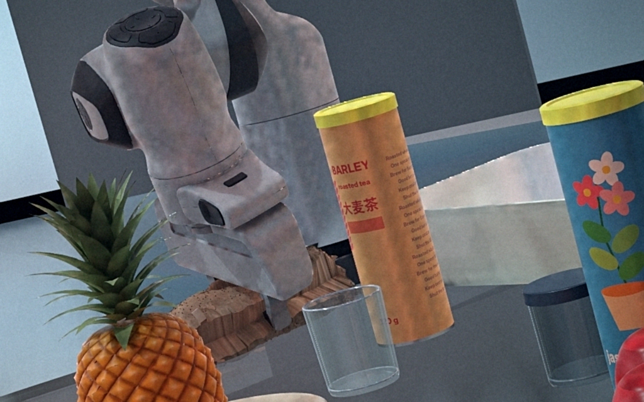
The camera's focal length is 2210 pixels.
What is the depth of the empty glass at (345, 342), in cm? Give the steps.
Real size ≈ 5.8 cm
Edges: (315, 350), (390, 332)
Apparent size = sqrt((390 - 315)^2 + (350 - 332)^2) = 77 px
Depth = focal length * real size / apparent size = 2210 * 5.8 / 77 = 166.5 cm
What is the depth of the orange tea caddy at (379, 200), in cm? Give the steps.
Real size ≈ 20.4 cm
Edges: (352, 99), (417, 342)
Apparent size = sqrt((417 - 352)^2 + (342 - 99)^2) = 252 px
Depth = focal length * real size / apparent size = 2210 * 20.4 / 252 = 178.9 cm
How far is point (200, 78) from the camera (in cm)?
187.2
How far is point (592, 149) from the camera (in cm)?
139.0
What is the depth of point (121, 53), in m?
1.860
